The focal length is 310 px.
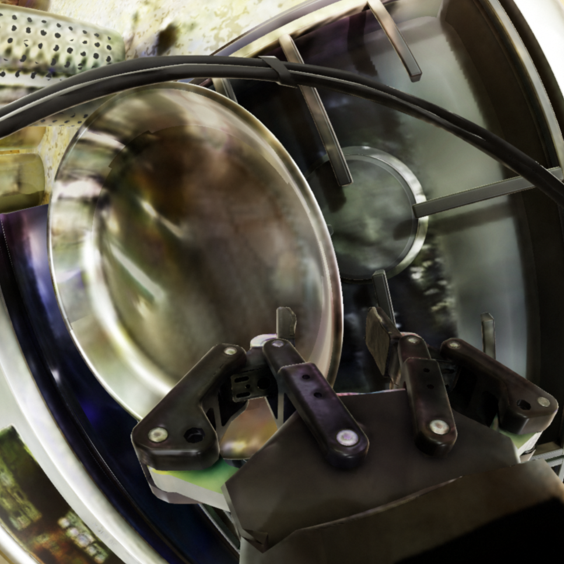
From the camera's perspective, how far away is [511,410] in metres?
0.074

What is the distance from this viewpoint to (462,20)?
12.8 cm

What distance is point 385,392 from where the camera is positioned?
92mm

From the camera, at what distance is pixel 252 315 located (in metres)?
0.215

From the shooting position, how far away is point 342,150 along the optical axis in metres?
0.206

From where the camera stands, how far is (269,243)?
0.638 ft

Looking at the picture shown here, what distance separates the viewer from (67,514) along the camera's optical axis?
8.26 inches

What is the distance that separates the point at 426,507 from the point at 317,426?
1.63 inches

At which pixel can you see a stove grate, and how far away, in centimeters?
(359, 3), 12.7 centimeters

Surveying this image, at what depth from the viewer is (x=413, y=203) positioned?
0.605 feet

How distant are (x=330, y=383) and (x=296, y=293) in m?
0.068

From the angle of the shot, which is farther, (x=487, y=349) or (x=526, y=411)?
(x=487, y=349)

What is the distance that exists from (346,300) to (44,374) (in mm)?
339

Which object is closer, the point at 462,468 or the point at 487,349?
the point at 462,468

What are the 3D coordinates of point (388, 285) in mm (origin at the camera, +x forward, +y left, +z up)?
(221, -79, -3)

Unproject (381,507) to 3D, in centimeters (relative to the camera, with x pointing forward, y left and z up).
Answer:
(3.7, -1.5, -3.5)

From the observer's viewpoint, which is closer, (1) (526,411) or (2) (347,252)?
(1) (526,411)

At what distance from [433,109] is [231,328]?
0.192m
